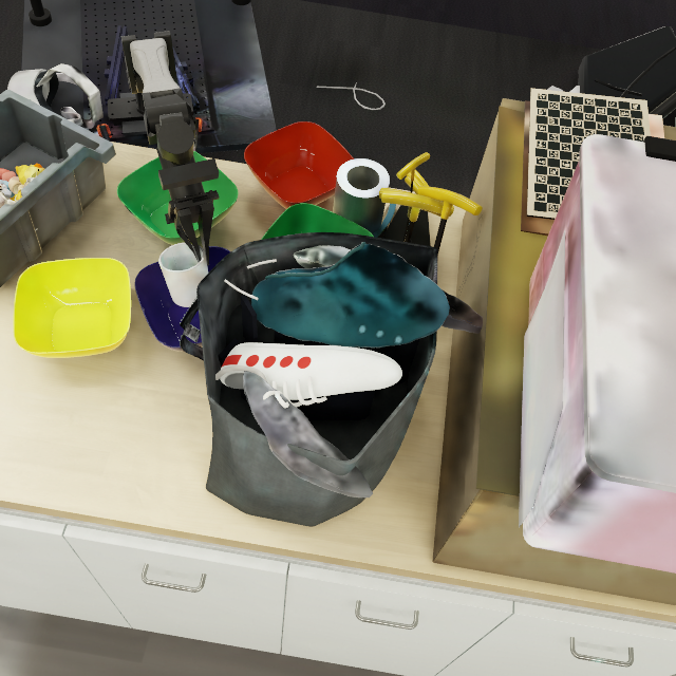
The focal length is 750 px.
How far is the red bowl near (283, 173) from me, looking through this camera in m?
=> 1.62 meters
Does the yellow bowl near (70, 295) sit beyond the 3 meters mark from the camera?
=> nope
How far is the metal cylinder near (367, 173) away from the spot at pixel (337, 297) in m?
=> 0.47 meters
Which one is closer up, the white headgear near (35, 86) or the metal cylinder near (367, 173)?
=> the metal cylinder
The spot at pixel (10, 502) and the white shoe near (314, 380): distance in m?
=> 0.55 meters
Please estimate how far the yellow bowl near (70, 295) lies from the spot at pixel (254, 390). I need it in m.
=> 0.54 meters
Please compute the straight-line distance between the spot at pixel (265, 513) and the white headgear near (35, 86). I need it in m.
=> 1.19 meters
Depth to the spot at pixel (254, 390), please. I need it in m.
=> 1.04 meters
